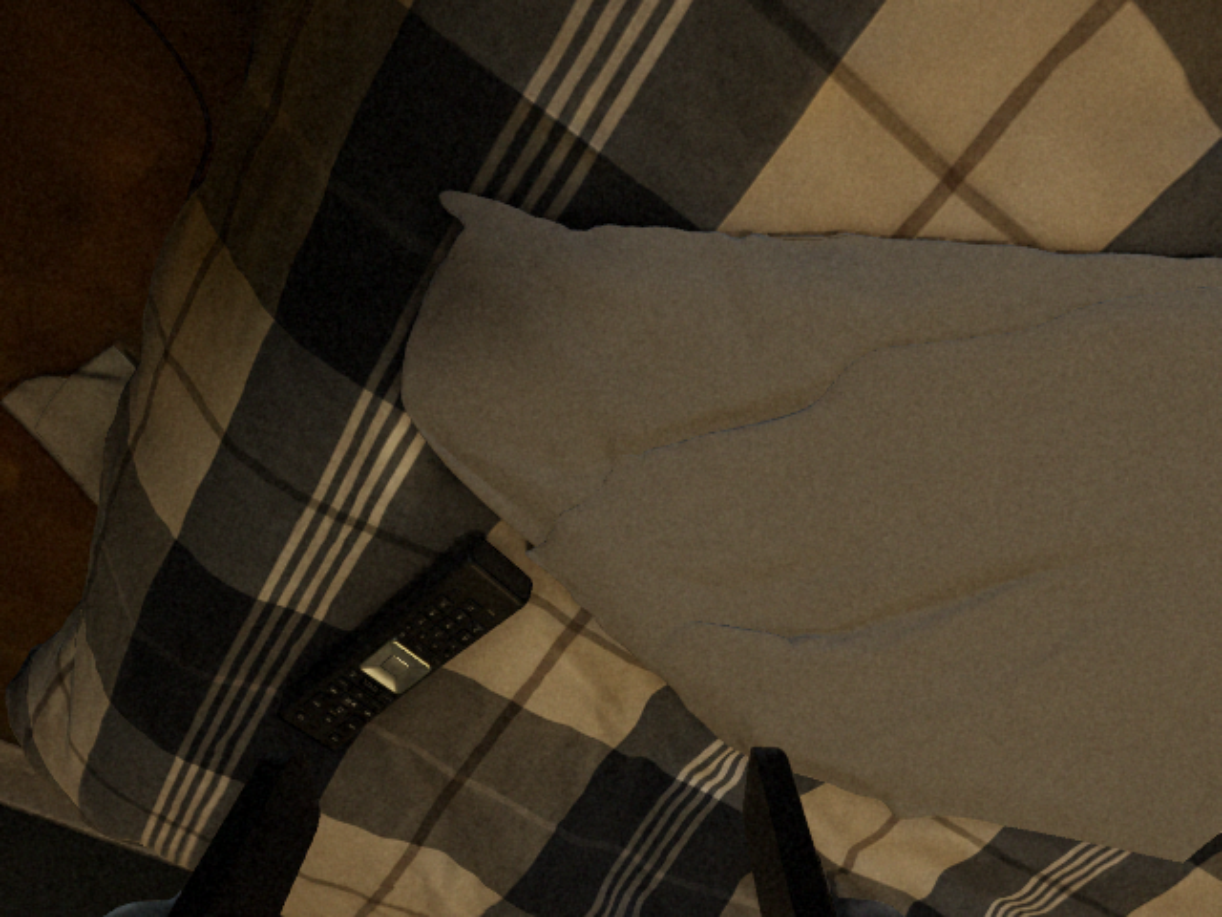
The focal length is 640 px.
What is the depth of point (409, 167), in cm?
28.1
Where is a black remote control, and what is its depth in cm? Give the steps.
Location: (403, 642)
Edges: (382, 620), (428, 675)
Apparent span = √((428 − 382)² + (675 − 620)²) = 72 px
Real span ≈ 4.4 cm
Distance from the camera = focal length × real span ÷ apparent span = 640 × 4.4 ÷ 72 = 39.1 cm
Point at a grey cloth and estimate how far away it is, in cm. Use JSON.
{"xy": [900, 618], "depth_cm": 38.7}
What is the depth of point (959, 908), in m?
0.515
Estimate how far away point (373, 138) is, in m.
0.277
